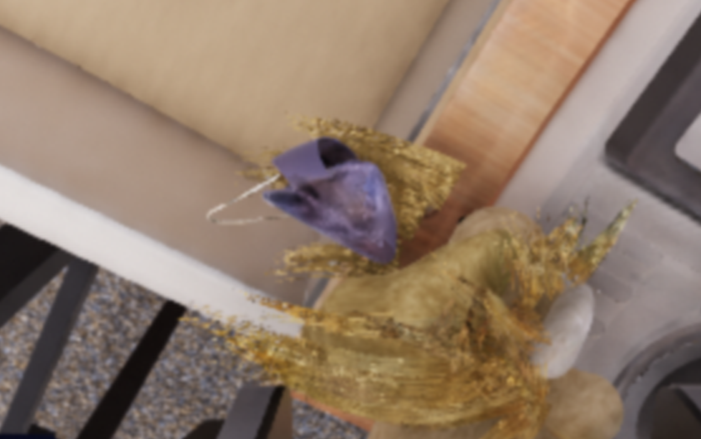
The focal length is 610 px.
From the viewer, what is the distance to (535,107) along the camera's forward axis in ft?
0.40

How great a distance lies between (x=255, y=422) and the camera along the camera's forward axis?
0.09 m

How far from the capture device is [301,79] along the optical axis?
214 millimetres

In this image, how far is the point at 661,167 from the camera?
0.340 feet

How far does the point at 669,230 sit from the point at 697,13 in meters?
0.04

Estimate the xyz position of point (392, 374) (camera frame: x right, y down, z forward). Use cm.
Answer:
(0.7, 2.3, 9.0)

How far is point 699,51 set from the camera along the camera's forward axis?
0.10 m

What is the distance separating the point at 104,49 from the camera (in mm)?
216

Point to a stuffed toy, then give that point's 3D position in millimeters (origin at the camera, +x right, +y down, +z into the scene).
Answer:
(432, 359), at (12, 20, 89)

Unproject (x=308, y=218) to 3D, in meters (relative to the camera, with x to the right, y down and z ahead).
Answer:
(-0.005, 0.000, 0.085)

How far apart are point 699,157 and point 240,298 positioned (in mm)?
110

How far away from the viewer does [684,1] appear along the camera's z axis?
0.336 feet

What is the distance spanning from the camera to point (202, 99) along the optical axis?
0.720 feet
